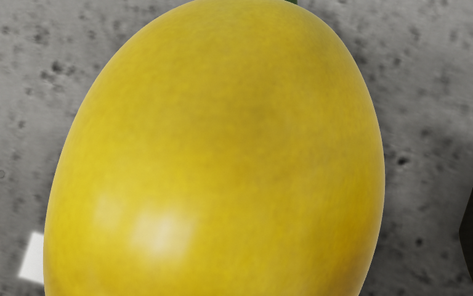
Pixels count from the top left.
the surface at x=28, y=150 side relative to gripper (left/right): left
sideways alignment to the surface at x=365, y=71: right 0.040 m
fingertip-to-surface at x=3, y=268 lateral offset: left 0.057 m
